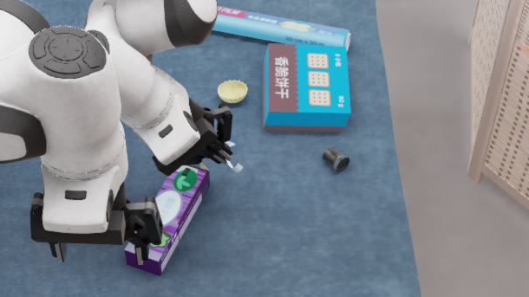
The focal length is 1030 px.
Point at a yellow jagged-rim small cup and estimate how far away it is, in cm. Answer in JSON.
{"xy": [238, 93], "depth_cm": 175.8}
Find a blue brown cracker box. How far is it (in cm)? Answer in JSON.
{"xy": [310, 71], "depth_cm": 172.1}
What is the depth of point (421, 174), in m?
2.584
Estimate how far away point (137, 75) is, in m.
1.309
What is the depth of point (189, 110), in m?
1.390
